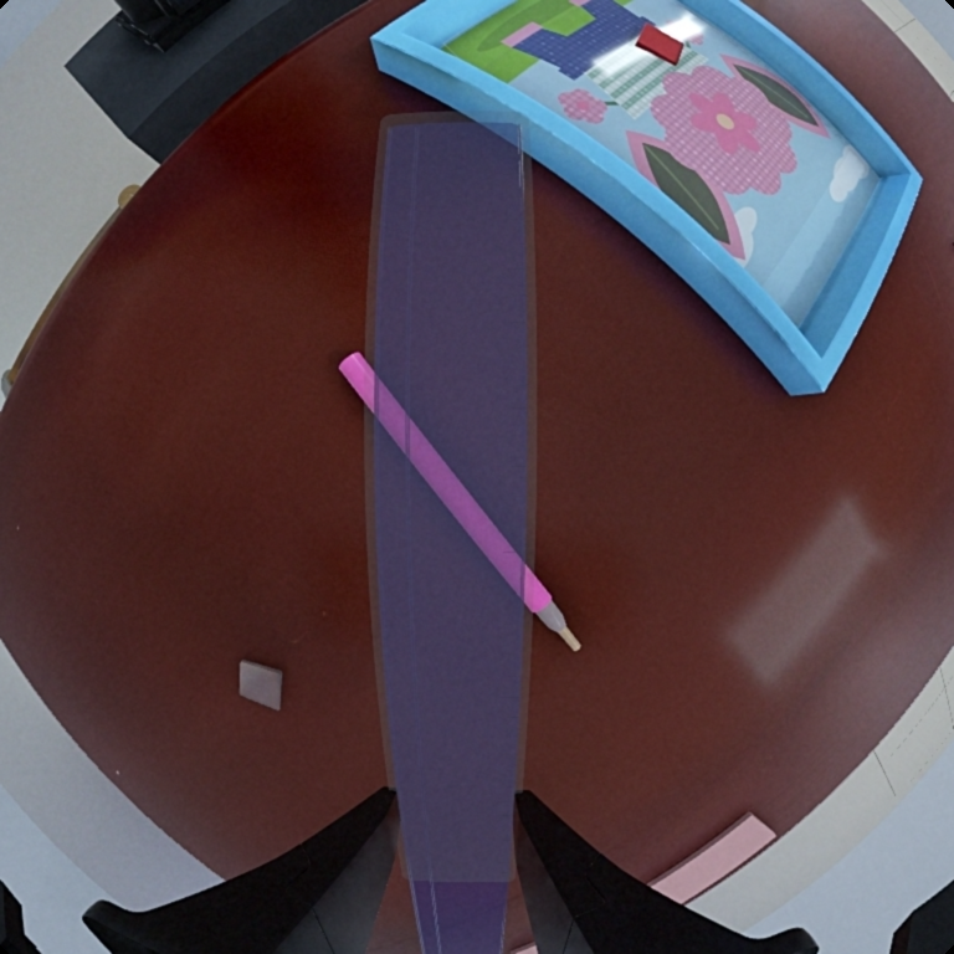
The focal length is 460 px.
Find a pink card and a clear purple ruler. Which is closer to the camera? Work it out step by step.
Pink card: pixel (749, 836), depth ≈ 14.2 cm
Clear purple ruler: pixel (426, 442), depth ≈ 8.4 cm
Depths: 8.4 < 14.2
Closer to the camera: clear purple ruler
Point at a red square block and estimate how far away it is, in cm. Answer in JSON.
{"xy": [650, 39], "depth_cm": 10.9}
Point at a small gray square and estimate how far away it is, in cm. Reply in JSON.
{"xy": [266, 691], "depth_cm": 13.6}
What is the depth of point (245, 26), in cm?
11.5
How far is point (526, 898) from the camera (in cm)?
6.9
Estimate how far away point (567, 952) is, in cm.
4.3
